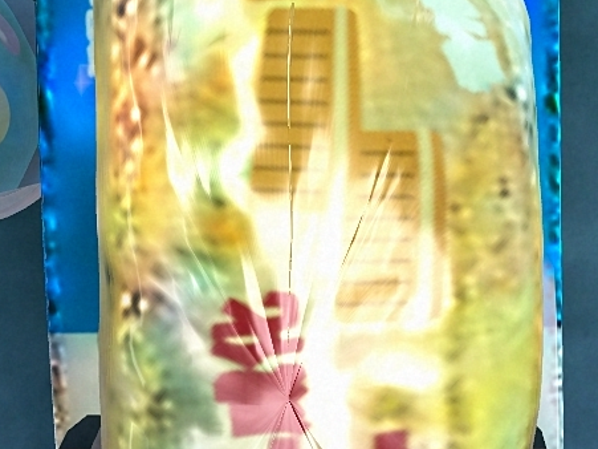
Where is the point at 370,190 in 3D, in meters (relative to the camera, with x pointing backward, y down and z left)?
(-0.134, -0.004, -0.009)

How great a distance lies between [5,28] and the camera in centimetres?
20.8

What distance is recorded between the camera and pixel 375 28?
135 mm

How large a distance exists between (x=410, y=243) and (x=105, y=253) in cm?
3.8

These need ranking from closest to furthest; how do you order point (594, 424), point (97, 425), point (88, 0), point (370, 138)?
point (370, 138) < point (97, 425) < point (88, 0) < point (594, 424)

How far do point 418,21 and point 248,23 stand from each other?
0.069ft

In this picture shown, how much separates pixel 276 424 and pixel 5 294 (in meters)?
0.146

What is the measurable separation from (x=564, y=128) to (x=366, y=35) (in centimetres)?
13.0

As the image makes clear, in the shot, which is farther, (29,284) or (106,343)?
(29,284)

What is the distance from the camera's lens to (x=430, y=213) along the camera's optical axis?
13.5 cm

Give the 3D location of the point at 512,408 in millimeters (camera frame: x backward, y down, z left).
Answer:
(-140, 23, -27)

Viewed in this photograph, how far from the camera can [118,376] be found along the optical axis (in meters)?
0.140

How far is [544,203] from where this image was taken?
0.676 feet

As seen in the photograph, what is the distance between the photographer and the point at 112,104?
0.139m

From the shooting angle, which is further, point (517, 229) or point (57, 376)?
point (57, 376)

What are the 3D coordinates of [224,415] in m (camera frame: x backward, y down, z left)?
(-0.137, 0.023, 0.009)

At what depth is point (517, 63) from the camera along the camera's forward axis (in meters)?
0.140

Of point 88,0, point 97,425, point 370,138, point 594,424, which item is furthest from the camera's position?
point 594,424

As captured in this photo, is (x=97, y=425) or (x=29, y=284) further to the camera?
(x=29, y=284)

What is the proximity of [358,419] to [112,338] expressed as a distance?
3.2 centimetres

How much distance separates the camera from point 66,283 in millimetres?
215

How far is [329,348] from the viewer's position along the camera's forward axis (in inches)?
5.35
